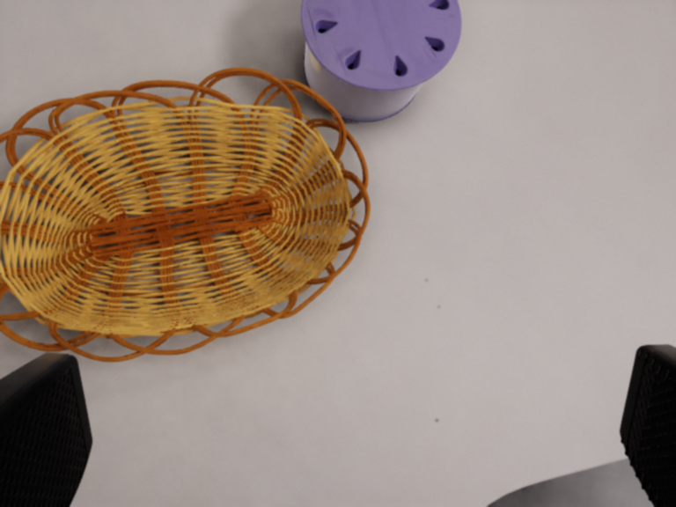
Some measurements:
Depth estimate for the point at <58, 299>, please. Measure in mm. 300 millimetres.
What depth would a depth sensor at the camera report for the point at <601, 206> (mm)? 363 millimetres.
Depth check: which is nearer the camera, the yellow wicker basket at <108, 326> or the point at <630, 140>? The yellow wicker basket at <108, 326>.
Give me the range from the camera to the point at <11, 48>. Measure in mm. 334 millimetres.
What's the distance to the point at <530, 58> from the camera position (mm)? 373 millimetres.
